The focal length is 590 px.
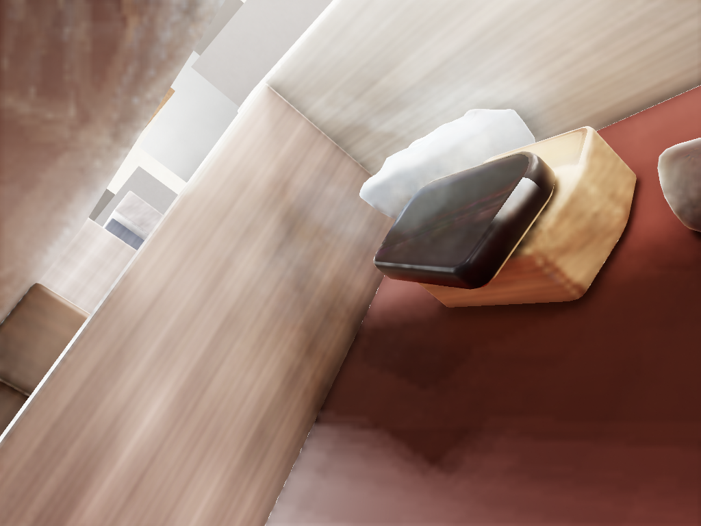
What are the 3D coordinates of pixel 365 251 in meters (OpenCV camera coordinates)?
(0.008, -0.006, 0.303)

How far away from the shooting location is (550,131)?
0.243m

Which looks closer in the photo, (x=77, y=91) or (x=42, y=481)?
(x=77, y=91)

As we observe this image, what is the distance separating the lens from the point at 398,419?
0.714 feet

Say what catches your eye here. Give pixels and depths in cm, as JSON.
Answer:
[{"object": "dark box", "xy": [467, 209], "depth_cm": 18.9}]

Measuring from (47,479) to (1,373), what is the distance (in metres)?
0.095

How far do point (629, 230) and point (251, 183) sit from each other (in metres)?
0.165

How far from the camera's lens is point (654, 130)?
0.204 meters

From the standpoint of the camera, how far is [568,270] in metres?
0.175

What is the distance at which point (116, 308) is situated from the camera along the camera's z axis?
23.2 cm

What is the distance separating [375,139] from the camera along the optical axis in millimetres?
293

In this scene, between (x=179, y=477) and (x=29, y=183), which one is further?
(x=179, y=477)

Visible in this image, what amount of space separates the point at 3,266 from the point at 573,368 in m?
0.146

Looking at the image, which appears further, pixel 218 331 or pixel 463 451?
pixel 218 331

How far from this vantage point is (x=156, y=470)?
228 millimetres

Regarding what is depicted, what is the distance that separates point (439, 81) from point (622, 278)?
117 mm

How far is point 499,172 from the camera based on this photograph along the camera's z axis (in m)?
0.187

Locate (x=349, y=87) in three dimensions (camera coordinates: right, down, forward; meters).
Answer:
(0.000, -0.081, 0.271)
